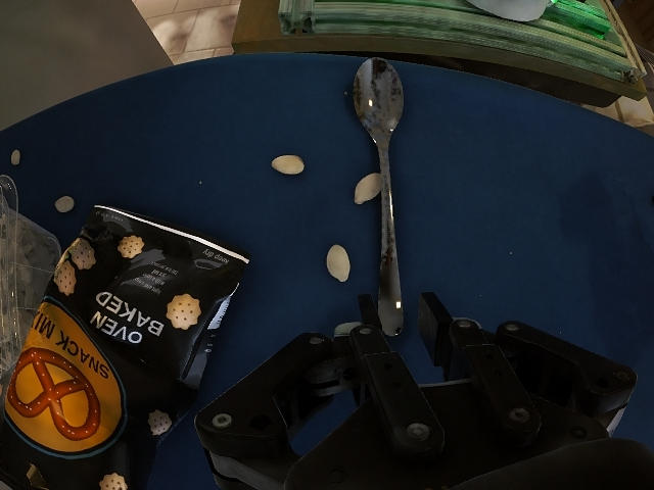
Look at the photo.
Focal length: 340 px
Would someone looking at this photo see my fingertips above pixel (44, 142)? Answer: no
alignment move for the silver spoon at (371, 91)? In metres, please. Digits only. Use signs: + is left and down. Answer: (+0.006, -0.122)
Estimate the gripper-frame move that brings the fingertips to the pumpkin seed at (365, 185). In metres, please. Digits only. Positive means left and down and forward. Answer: (+0.013, -0.060, +0.042)
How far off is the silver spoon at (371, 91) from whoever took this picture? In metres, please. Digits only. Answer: 0.206
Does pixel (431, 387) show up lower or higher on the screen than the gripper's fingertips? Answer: lower
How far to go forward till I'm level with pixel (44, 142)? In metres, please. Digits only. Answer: 0.066
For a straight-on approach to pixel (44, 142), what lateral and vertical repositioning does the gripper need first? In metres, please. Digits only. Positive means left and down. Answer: (+0.279, -0.108)
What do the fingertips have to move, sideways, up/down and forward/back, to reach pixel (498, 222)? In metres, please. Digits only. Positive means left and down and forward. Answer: (-0.072, -0.040, +0.038)
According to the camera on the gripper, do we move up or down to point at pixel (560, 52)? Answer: up
